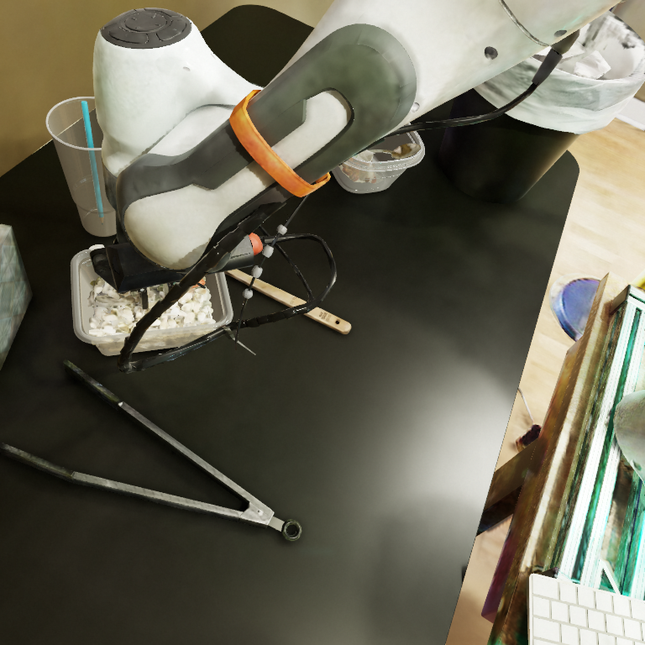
Pixel <154, 254> has a depth from the camera of 432 millimeters.
From the viewpoint of this photo, the crumpled paper at pixel <600, 66> is 881 millimeters away.
The real-world distance between pixel <551, 101> and pixel <207, 483> is approximately 697 millimeters.
The estimated distance from pixel <426, 157> to the crumpled paper at pixel <600, 66> is 315 millimeters.
Pixel <269, 606> sits 597 millimeters from the camera.
The scene depth at pixel <207, 483> is 654 millimeters.
A string stretched from pixel <154, 254> to pixel <18, 169> would measure 561 millimeters.
The distance from the camera to pixel <426, 157> is 1083 millimeters.
